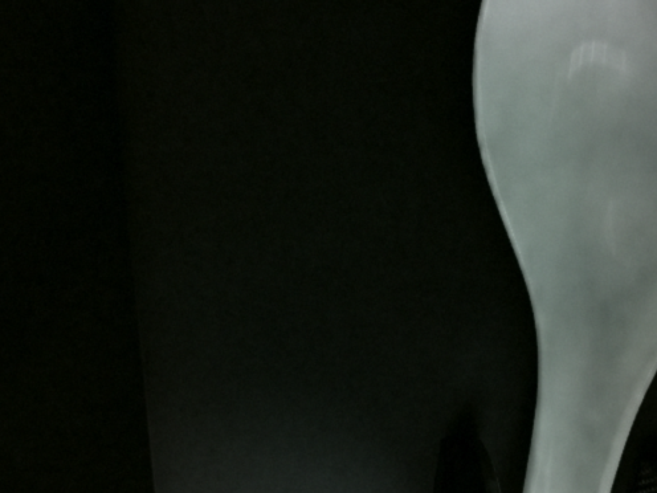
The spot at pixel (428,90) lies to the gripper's left.
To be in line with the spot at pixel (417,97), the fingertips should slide 3 centimeters to the left.
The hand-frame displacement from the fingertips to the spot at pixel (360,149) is 4 centimeters to the left, 6 centimeters up and 1 centimeter forward.
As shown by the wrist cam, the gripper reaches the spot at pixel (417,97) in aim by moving up.
